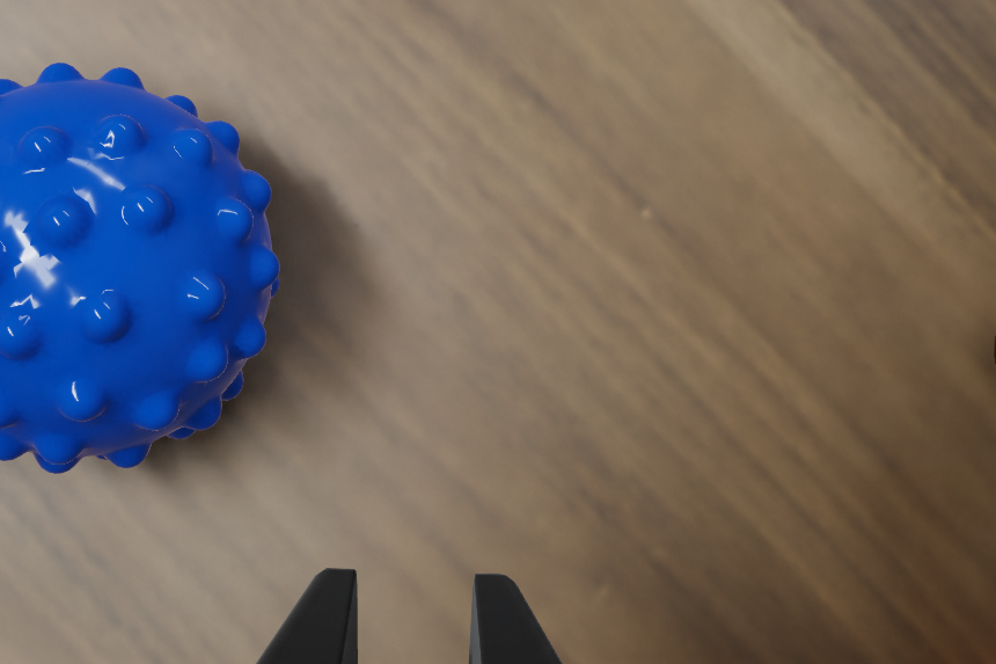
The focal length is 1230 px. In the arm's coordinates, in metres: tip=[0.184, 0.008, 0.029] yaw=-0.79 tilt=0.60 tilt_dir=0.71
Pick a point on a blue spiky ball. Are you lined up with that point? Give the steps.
Blue spiky ball: pixel (42, 292)
Going straight down, the gripper lands at: (385, 492)
Gap right in the picture ≈ -0.048 m
Gap up in the picture ≈ 0.031 m
Picture right, in the arm's axes = (cos(yaw), sin(yaw)) = (cos(-0.79), sin(-0.79)) = (0.704, -0.710)
Picture up, in the arm's axes = (-sin(yaw), cos(yaw)) = (0.710, 0.704)
Move = gap right × picture right + gap up × picture up = -0.048 × (0.704, -0.710) + 0.031 × (0.710, 0.704) = (-0.012, 0.056) m
New position = tip + move = (0.184, 0.008) + (-0.012, 0.056) = (0.172, 0.064) m
Length of the move = √((-0.012)² + 0.056²) = 0.057 m
Lined up (within 0.02 m)? 0.057 ≥ 0.02, so no
